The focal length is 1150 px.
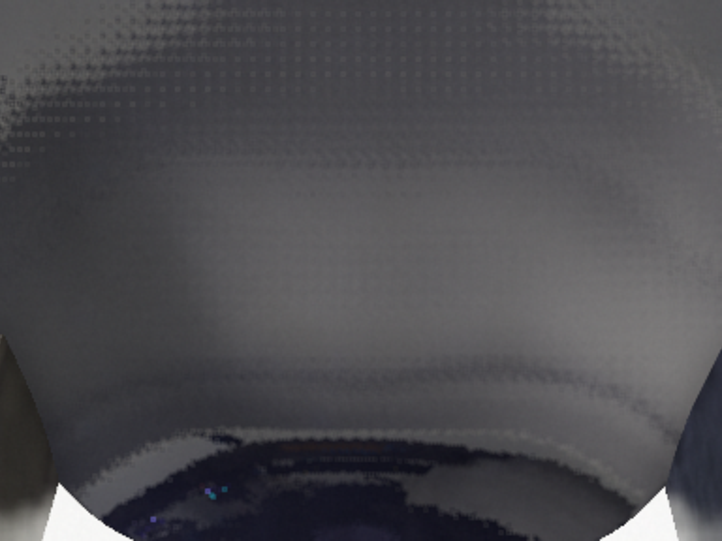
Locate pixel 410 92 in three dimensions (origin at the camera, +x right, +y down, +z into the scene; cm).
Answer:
(0.3, -1.1, 7.3)

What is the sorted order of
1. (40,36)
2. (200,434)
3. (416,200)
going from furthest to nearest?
(200,434), (416,200), (40,36)

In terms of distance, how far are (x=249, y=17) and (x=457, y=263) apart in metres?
0.031

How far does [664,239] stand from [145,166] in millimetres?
35

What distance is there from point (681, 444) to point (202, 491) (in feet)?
0.148

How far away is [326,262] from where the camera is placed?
0.091m

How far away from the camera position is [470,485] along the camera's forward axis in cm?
11.2

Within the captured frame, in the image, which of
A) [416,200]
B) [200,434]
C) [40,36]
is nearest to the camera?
[40,36]

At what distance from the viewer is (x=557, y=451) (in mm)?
105

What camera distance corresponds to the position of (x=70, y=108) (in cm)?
6.9

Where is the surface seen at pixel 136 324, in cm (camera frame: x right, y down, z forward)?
(-1.8, 0.4, 9.2)

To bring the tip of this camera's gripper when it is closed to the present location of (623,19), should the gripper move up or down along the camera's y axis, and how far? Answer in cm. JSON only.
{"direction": "up", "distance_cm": 1.7}

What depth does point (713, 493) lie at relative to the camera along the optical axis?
0.084m

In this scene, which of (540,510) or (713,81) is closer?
(713,81)

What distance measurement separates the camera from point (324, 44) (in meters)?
0.069

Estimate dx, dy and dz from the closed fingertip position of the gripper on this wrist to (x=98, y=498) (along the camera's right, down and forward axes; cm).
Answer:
(-2.3, 1.8, 0.0)

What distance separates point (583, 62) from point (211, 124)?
24 mm

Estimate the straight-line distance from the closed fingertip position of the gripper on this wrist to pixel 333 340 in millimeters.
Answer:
4

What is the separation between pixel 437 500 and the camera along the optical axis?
0.373 feet

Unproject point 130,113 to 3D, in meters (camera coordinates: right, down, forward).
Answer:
(-0.014, -0.010, 0.072)

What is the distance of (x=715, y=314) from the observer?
0.262 feet

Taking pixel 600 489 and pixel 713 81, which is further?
pixel 600 489

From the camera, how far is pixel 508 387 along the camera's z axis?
10.3 cm

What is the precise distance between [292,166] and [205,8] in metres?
0.017

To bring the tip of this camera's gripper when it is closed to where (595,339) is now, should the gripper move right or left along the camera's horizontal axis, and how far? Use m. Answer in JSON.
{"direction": "right", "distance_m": 0.019}
